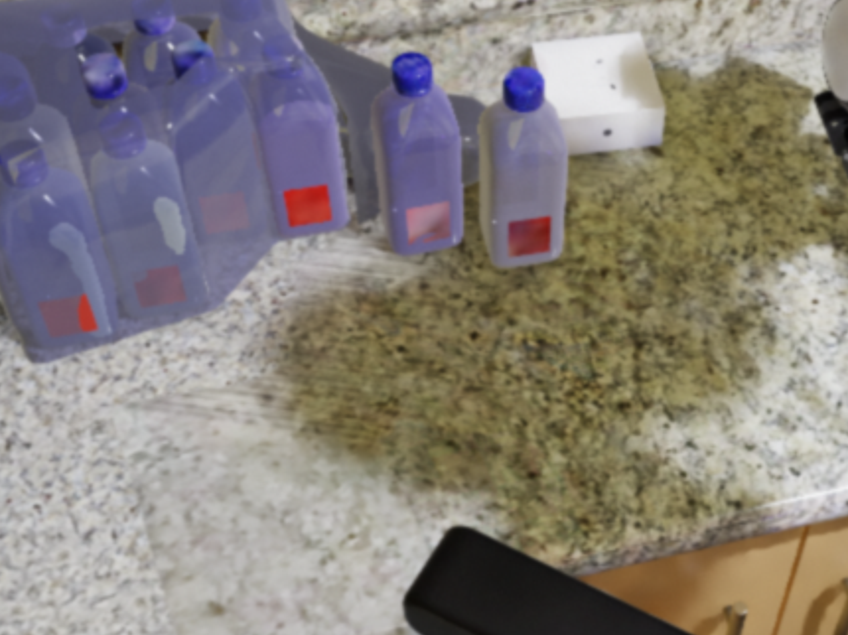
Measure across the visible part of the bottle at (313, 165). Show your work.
Actual size ≈ 5.7 cm
Opposite edges: (266, 174), (341, 161)
Apparent size = √((341 - 266)² + (174 - 161)²) = 76 px
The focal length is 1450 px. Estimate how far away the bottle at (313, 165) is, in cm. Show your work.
Distance = focal length · actual size / apparent size = 1450 · 5.7 / 76 = 108.8 cm
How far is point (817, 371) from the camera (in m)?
1.12
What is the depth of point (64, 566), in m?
0.98
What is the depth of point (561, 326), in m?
1.13
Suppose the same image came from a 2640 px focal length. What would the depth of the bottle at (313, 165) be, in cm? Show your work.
Distance = focal length · actual size / apparent size = 2640 · 5.7 / 76 = 198.0 cm
